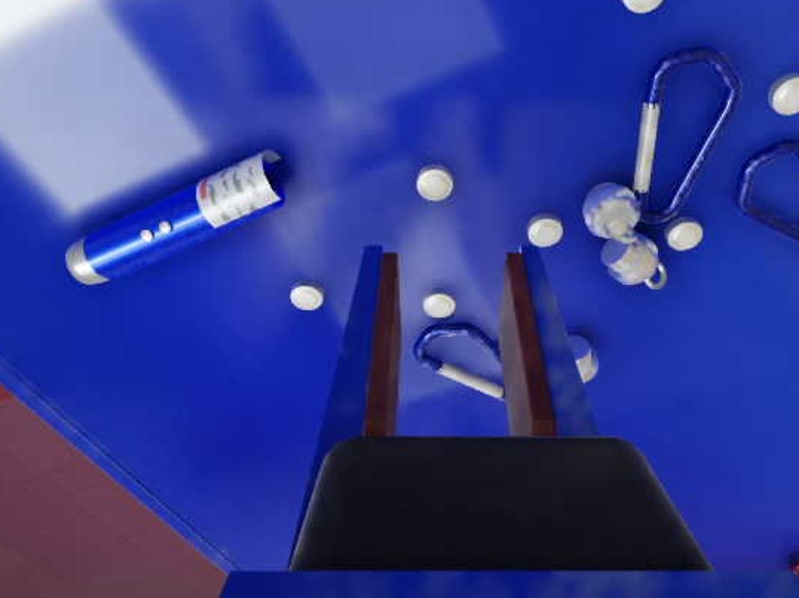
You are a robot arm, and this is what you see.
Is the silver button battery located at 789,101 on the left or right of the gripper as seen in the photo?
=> Right
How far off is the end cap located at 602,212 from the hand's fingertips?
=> 46 mm
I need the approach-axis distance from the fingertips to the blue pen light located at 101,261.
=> 24 mm
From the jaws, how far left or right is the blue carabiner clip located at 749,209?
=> 76 mm right
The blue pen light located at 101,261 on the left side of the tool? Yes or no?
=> Yes
